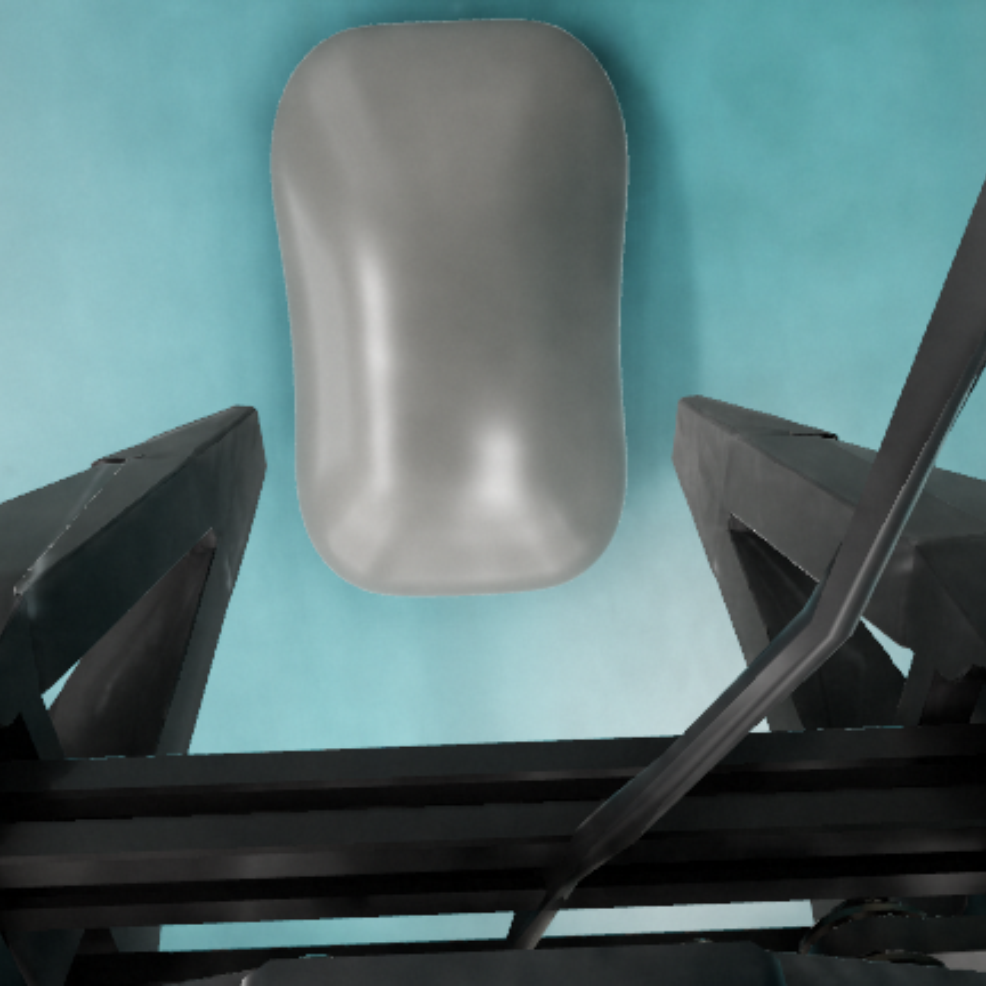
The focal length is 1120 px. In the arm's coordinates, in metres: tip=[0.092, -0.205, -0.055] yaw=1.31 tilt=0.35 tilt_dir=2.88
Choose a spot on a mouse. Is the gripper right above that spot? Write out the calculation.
Mouse: pixel (421, 375)
Going straight down, the gripper lands at: (466, 395)
Error right in the image ≈ -0.007 m
Error up in the image ≈ 0.003 m
Image right, in the arm's axes = (cos(yaw), sin(yaw)) = (cos(1.31), sin(1.31)) = (0.258, 0.966)
Image up, in the arm's axes = (-sin(yaw), cos(yaw)) = (-0.966, 0.258)
Move = error right × image right + error up × image up = -0.007 × (0.258, 0.966) + 0.003 × (-0.966, 0.258) = (-0.005, -0.006) m
New position = tip + move = (0.092, -0.205) + (-0.005, -0.006) = (0.087, -0.211) m
Length of the move = √((-0.005)² + (-0.006)²) = 0.008 m
Lined up (within 0.02 m)? 0.008 < 0.02, so yes
